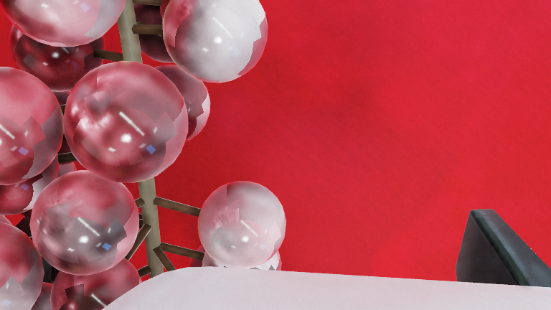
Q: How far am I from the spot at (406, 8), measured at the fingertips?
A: Approximately 0.158 m.
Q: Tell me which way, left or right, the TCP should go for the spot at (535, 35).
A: Right, that's it.
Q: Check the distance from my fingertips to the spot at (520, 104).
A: About 0.168 m from the spot at (520, 104).
